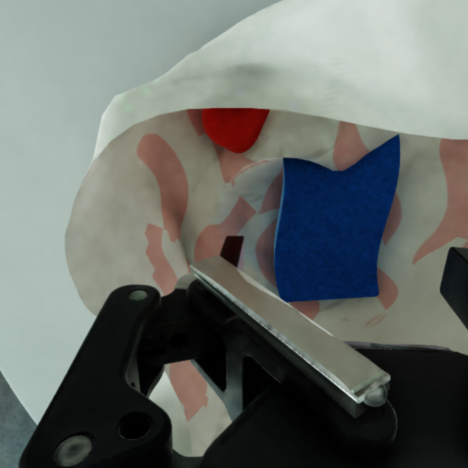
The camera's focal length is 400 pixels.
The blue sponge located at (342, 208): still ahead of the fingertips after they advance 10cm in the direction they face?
no
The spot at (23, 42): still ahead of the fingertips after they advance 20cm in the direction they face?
no
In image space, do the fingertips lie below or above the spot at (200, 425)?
In the camera image, the fingertips are above the spot at (200, 425).
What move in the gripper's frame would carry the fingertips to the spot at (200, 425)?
Move the gripper 7.0cm left, 12.4cm down and 1.9cm forward.
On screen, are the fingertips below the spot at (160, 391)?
No.
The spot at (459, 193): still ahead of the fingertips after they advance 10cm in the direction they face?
no
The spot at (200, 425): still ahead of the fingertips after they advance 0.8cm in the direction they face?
yes
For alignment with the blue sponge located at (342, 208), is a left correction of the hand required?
no
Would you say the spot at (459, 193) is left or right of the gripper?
That's right.
